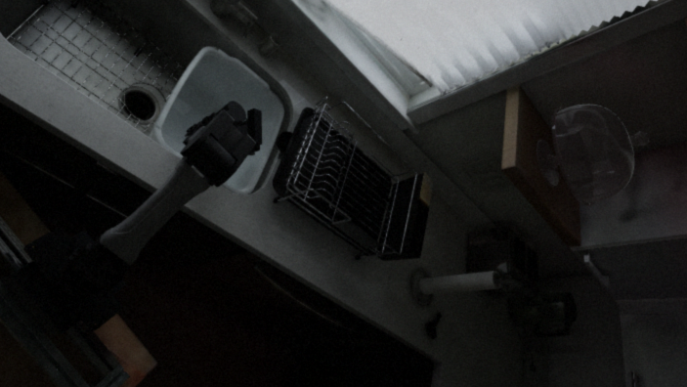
1. Find out if the black rack @ (414, 238) is farther than 300 cm from the camera
no
2. Find out if the sink bottom grid @ (75, 3) is farther than 59 cm from the camera
yes
3. Find out if the metal dish rack @ (357, 232) is farther than 280 cm from the camera
no
4. Find out if the point at (123, 194) is farther than 250 cm from the camera
no
5. Find out if the point at (470, 236) is farther than 90 cm from the camera
yes
